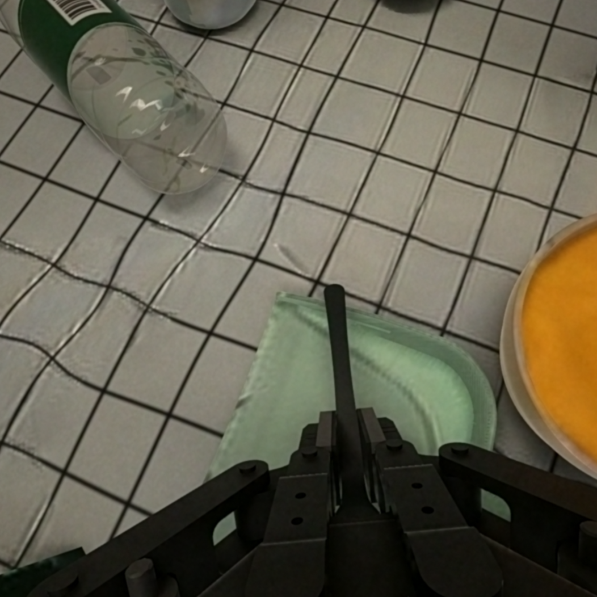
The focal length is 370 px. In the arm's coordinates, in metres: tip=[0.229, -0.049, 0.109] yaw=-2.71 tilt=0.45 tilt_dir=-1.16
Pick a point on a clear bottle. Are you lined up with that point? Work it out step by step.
Clear bottle: pixel (72, 32)
Going straight down, the gripper lands at: (347, 440)
Error right in the picture ~ -0.117 m
Error up in the picture ~ 0.209 m
Picture right, in the arm's axes = (cos(yaw), sin(yaw)) = (cos(-2.71), sin(-2.71)) = (-0.908, -0.418)
Picture up, in the arm's axes = (-sin(yaw), cos(yaw)) = (0.418, -0.908)
Move = error right * picture right + error up * picture up = -0.117 * (-0.908, -0.418) + 0.209 * (0.418, -0.908) = (0.194, -0.141) m
Target = tip + move = (0.229, -0.049) + (0.194, -0.141) = (0.423, -0.190) m
Length of the move = sqrt(0.194**2 + (-0.141)**2) = 0.240 m
Lined up (within 0.02 m)? 0.240 >= 0.02, so no
